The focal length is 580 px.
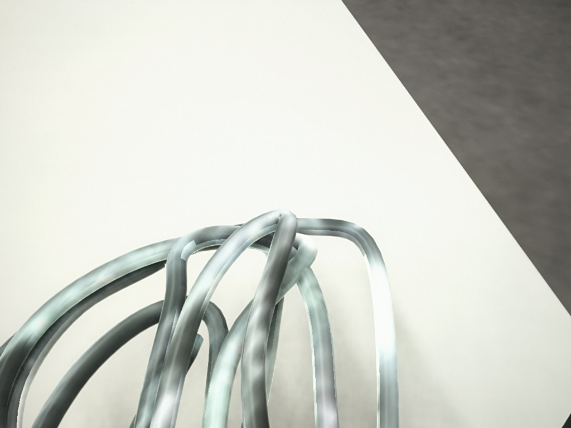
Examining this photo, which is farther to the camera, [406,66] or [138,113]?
[406,66]

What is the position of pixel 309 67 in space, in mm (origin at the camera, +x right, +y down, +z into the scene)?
(17, -103, 403)

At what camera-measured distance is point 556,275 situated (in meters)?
1.19

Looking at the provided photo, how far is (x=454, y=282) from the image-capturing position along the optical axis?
0.904 feet

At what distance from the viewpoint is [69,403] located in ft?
0.54

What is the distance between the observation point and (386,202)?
31.2 centimetres

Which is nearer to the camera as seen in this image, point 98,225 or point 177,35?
point 98,225

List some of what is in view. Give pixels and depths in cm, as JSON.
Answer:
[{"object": "coiled grey cable", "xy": [286, 253], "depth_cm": 17.1}]

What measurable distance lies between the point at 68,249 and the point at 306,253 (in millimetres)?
160

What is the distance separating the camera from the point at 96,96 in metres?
0.38

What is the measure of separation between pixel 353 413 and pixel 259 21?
0.32m

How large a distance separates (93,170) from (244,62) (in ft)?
0.45

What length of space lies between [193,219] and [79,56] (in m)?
0.19

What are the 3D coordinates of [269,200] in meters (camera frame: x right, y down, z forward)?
(-0.009, -0.007, 0.315)

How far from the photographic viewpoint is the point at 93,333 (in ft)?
0.85

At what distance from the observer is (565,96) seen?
5.257 ft

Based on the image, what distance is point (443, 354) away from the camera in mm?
250
